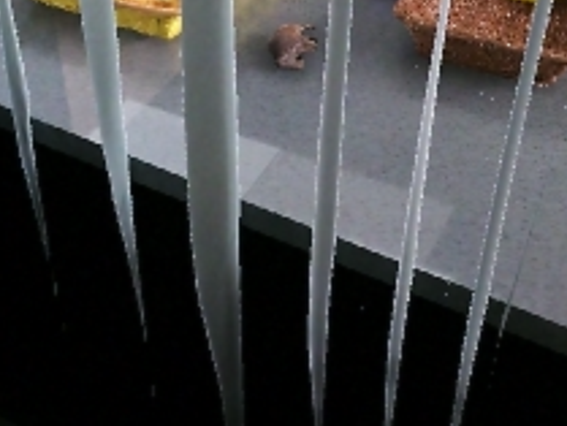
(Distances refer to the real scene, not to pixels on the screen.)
### For the log: distance between the point at column 476, row 126 and the point at column 180, row 313?
Estimated: 0.455 meters.

### Is the point at column 183, row 4 less than 0.29 meters out from the lens? Yes or no?
no

### Looking from the camera, how much further away is the point at column 180, row 313 than the point at column 476, row 126?
The point at column 180, row 313 sits 0.184 meters further back.

### I want to know how far the point at column 212, row 299 is from the camera.
Close to 0.980 meters.

### Please report the distance between the lens and the point at column 242, row 245.
About 1.107 meters.

### Camera-to-point at column 169, row 207 range?
I'd say 1.131 meters.

